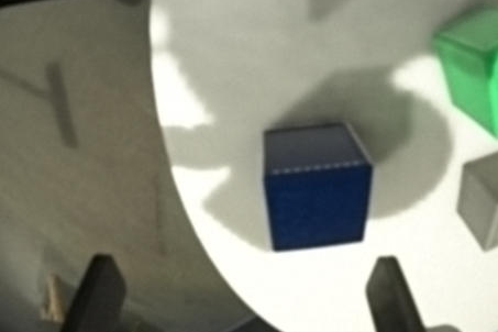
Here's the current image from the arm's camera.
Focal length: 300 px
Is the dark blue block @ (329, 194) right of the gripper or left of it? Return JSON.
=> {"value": "right"}
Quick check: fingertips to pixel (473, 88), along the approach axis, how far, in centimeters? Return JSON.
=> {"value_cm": 5.6}
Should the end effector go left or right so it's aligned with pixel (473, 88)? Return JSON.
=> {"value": "right"}
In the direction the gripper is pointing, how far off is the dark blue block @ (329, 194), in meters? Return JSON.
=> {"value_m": 0.038}
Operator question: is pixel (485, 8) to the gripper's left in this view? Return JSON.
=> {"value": false}
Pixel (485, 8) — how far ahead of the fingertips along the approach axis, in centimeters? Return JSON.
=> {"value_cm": 8.6}
